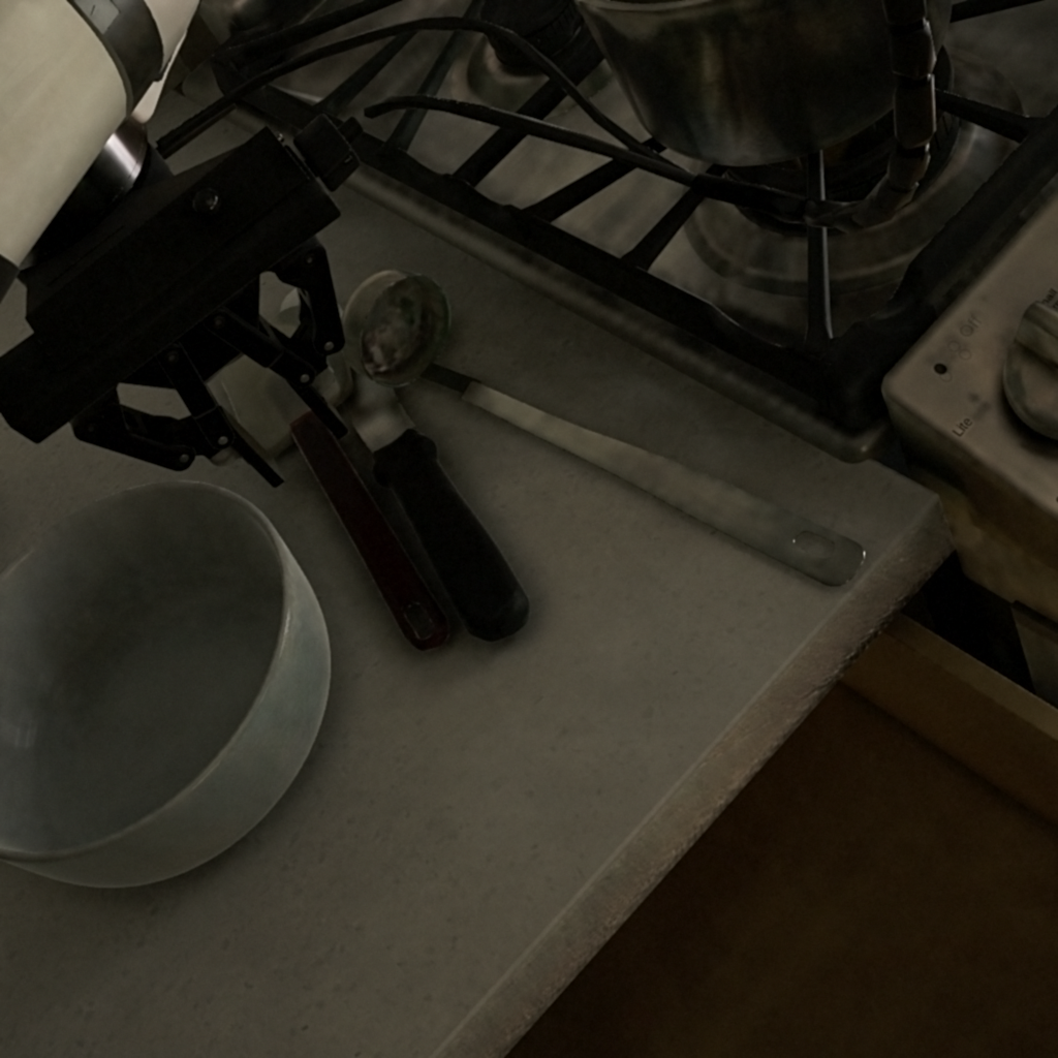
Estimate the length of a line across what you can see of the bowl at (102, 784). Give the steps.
True size ≈ 17.8 cm
Edge pixels: (165, 481), (165, 879)
Size in pixels = 879 − 481 = 398 px
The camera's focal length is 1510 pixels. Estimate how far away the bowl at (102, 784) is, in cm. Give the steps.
Depth = focal length × true size / size in pixels = 1510 × 17.8 / 398 = 67.5 cm
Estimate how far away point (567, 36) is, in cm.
88.9
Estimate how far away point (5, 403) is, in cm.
54.0
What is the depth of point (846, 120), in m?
0.647
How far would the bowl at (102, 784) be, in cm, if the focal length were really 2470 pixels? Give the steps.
Depth = focal length × true size / size in pixels = 2470 × 17.8 / 398 = 110.5 cm
